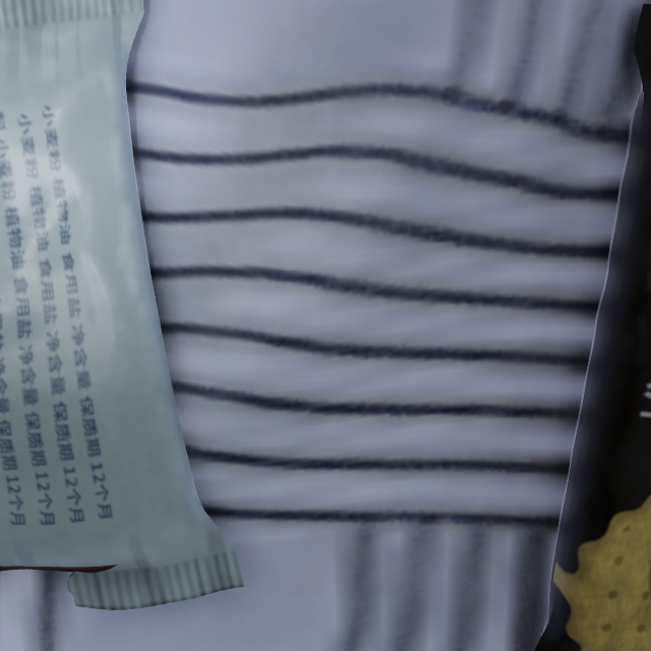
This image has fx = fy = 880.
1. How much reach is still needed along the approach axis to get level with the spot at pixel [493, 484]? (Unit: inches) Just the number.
2.1
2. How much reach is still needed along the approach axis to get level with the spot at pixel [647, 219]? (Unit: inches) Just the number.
2.2
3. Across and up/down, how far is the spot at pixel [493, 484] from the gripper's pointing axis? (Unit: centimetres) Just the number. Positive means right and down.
[+3.6, +3.6]
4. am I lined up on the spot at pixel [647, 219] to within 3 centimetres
no
